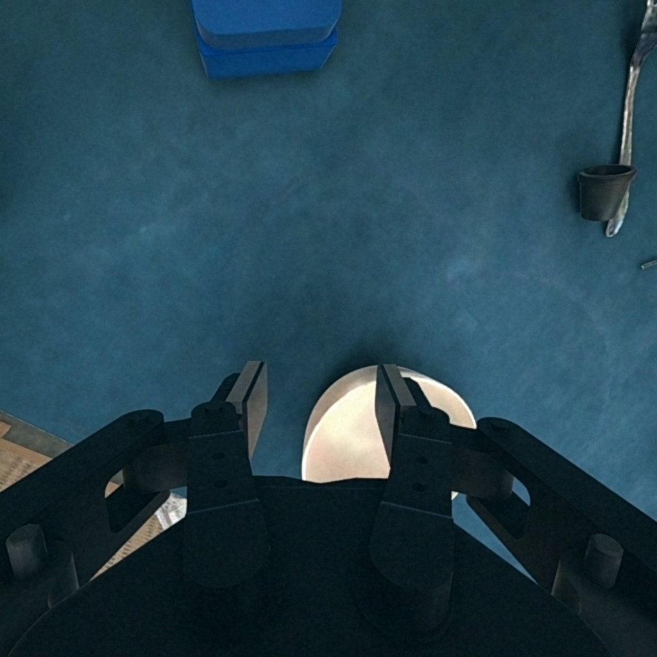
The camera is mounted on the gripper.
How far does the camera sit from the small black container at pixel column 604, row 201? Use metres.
0.256
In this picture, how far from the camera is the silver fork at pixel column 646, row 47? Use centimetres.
24.4
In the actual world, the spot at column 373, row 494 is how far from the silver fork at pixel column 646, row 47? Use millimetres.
324
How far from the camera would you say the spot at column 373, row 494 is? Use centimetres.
8.1
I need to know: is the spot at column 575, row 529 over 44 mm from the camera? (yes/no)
Yes
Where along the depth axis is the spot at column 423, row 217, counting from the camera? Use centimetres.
26.0
